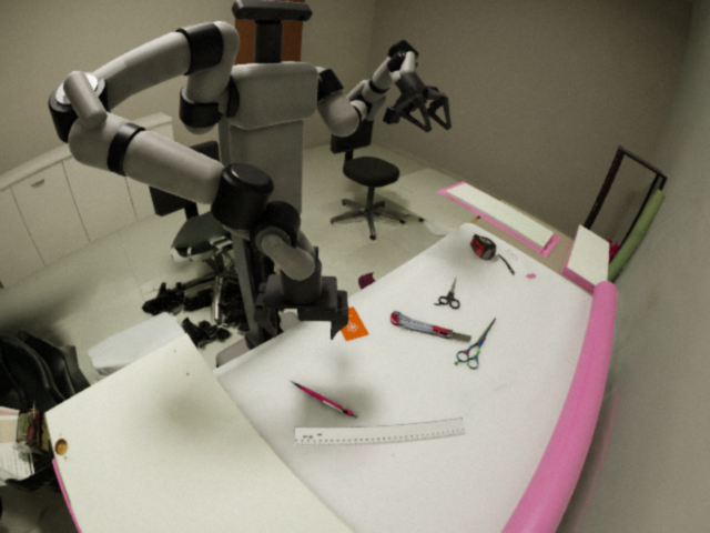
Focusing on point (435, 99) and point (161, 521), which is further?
point (435, 99)

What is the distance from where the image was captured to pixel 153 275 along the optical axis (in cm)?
186.9

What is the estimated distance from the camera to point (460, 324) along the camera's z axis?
70.6cm

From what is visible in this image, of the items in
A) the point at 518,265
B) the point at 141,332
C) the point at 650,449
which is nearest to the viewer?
the point at 650,449

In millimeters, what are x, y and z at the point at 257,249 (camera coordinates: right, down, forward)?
(-116, -20, 359)

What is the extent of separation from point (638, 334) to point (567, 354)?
2.377 ft

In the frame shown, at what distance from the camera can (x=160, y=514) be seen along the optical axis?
11.93 inches

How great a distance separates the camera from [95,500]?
0.278 m

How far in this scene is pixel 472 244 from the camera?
95.2 cm

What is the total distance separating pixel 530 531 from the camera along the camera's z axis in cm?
28.7

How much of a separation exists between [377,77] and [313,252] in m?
0.637

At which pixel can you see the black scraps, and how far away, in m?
[166,297], 1.621 m

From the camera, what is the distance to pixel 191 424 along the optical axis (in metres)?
0.437

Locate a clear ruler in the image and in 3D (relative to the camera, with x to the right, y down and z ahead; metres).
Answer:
(344, 433), at (-0.018, 0.287, 0.484)

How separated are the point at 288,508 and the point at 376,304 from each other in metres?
0.482

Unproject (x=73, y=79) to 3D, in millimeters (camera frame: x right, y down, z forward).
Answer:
(-340, -226, 217)

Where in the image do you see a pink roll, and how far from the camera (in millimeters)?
[578, 429], 414 millimeters

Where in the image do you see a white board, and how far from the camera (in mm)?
(472, 195), 1229 mm

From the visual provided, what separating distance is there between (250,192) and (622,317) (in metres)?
1.830

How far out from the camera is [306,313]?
0.418 meters

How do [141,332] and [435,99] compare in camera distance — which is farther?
[141,332]
